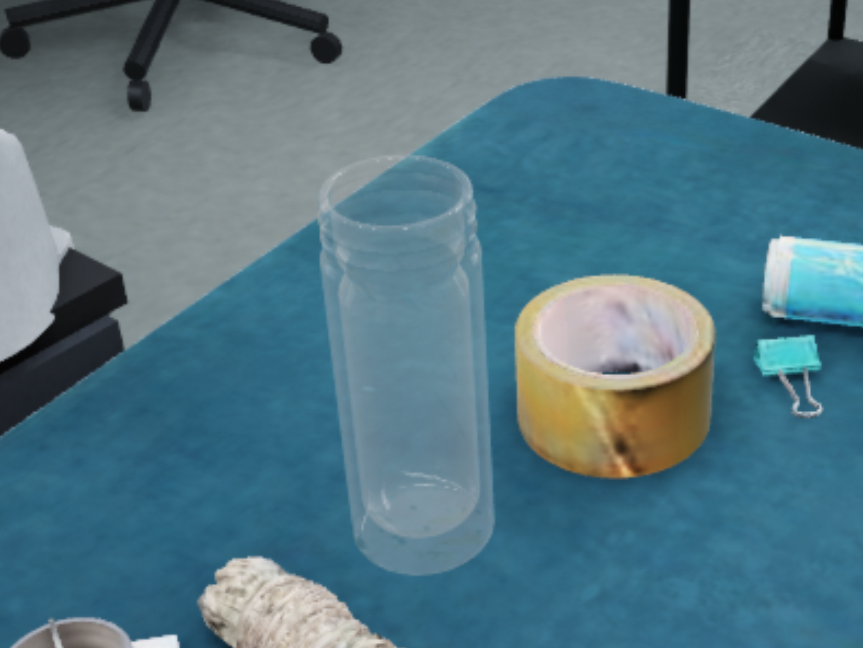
The tape roll at pixel column 682, row 333 is approximately 98 millimetres in width.
Tip to tip, the clear tumbler measures about 191 millimetres.
For the clear tumbler, the width is 64 millimetres.
Out of the tape roll at pixel column 682, row 333 and the clear tumbler, closest to the camera is the clear tumbler.
The 3D distance between the tape roll at pixel column 682, row 333 and the clear tumbler at pixel column 428, row 375 comes to 190 millimetres.
